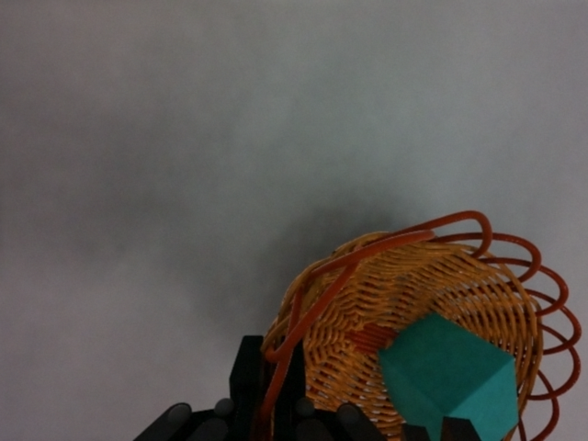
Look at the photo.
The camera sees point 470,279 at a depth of 12.3 cm.
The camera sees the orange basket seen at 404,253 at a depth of 9.8 cm.
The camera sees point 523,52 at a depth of 17.7 cm.
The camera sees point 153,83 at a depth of 9.9 cm.
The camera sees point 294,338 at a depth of 6.1 cm.
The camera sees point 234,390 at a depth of 6.6 cm.
